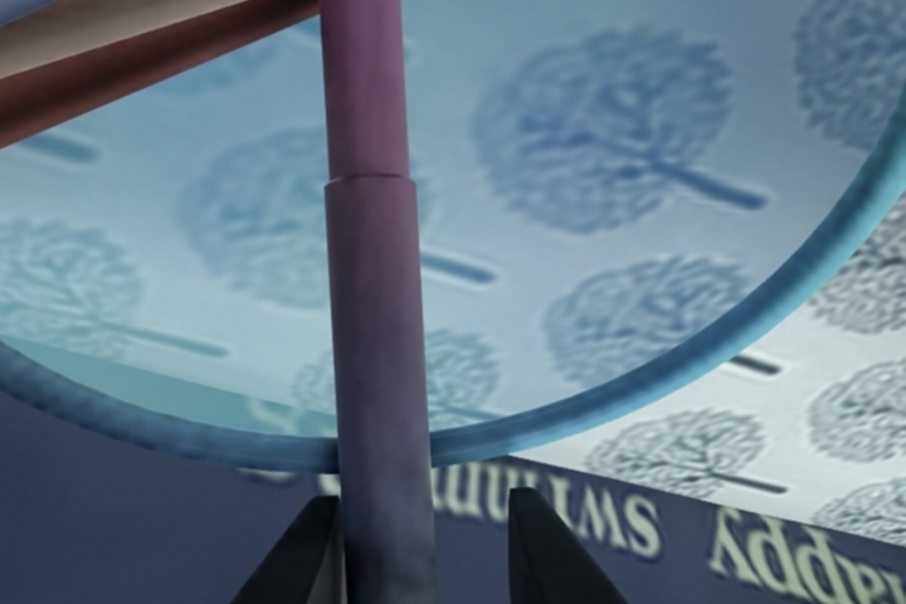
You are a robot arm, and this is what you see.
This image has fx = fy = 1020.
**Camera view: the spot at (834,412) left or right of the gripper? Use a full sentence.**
Aligning the TCP with the spot at (834,412) requires a shift to the right.

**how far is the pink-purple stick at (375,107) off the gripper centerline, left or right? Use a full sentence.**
The off-center distance of the pink-purple stick from the gripper centerline is 5 mm left.

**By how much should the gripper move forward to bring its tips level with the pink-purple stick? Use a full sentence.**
The axial distance from the jaws to the pink-purple stick is 12 mm.

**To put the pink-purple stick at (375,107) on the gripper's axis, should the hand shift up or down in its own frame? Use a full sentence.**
To aim directly at the pink-purple stick at (375,107), the end effector must shift, in its own frame, up.

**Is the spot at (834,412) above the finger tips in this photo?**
Yes.

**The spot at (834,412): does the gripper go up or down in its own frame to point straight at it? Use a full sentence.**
To aim directly at the spot at (834,412), the end effector must shift, in its own frame, down.

